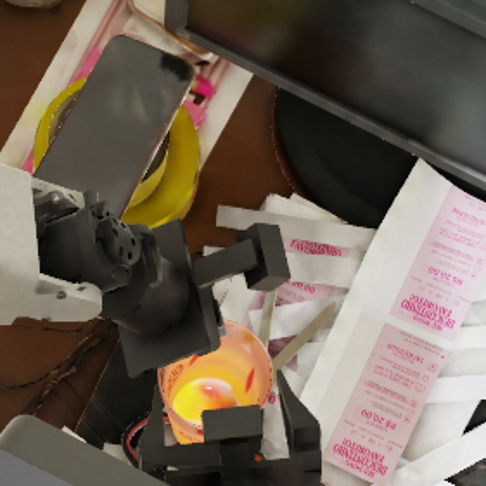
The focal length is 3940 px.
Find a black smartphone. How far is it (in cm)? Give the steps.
Pixel: (123, 89)
Endpoints: (74, 100), (160, 145)
Size in the image = sqrt((160 - 74)^2 + (145 - 100)^2) = 97 px
Physical size ≈ 7.7 cm
Depth = focal length * physical size / size in the image = 3940 * 7.7 / 97 = 312.8 cm
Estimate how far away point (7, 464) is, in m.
2.126
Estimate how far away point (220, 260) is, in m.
2.814
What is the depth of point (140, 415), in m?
3.100
